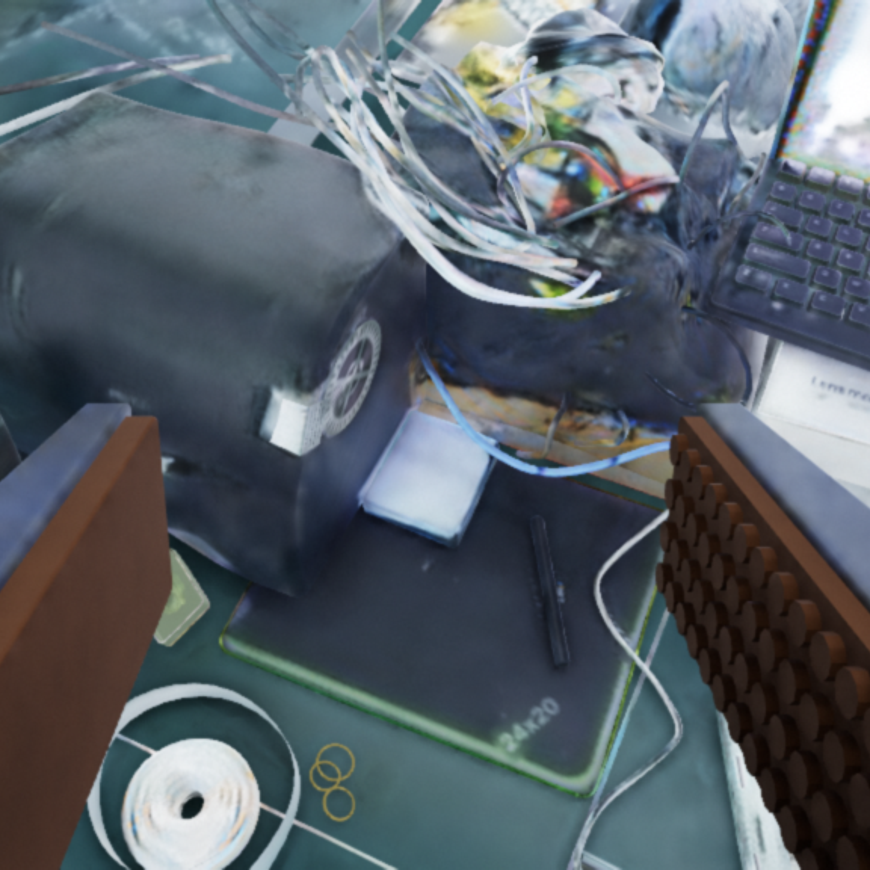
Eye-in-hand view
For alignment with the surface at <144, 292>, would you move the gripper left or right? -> left
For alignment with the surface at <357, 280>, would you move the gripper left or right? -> left
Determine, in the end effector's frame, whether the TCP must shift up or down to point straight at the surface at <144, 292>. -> down
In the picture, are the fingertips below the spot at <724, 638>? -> no
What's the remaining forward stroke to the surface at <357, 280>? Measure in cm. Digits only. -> 41.7
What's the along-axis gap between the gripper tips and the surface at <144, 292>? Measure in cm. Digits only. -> 42.2
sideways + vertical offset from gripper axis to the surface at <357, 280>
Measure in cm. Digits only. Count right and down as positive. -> (-1.9, 6.9)
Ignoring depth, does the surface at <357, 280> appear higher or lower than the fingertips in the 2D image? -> higher
